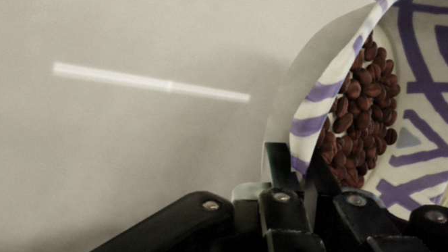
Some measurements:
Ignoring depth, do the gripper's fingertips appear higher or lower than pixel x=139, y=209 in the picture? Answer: higher
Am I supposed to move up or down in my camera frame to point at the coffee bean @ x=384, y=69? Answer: up
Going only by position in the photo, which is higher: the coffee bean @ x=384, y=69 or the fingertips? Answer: the coffee bean @ x=384, y=69
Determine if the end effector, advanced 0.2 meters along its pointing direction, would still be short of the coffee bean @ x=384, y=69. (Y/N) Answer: N
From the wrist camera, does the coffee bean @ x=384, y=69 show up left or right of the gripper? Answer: right
